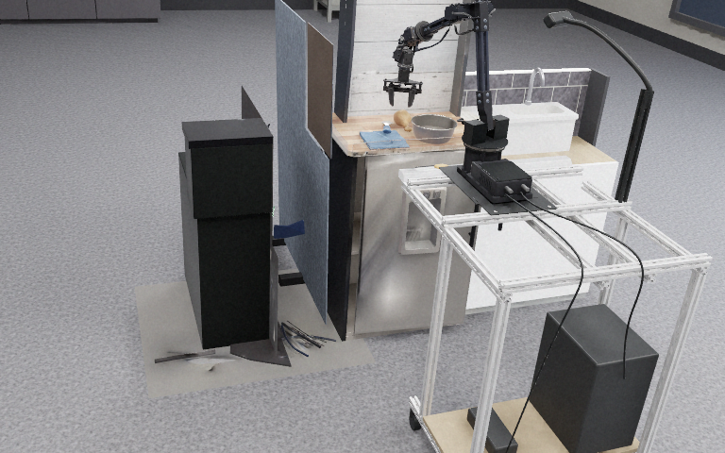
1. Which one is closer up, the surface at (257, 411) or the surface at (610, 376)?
the surface at (610, 376)
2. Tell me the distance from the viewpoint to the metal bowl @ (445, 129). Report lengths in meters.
about 1.9 meters
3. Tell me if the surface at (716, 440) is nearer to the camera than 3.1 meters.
yep
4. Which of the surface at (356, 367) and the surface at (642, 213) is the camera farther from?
the surface at (642, 213)
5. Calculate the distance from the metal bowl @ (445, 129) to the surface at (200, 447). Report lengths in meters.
about 1.0 meters
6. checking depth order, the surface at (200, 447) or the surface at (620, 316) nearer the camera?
the surface at (200, 447)
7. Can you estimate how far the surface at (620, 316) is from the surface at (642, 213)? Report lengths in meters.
about 0.8 meters
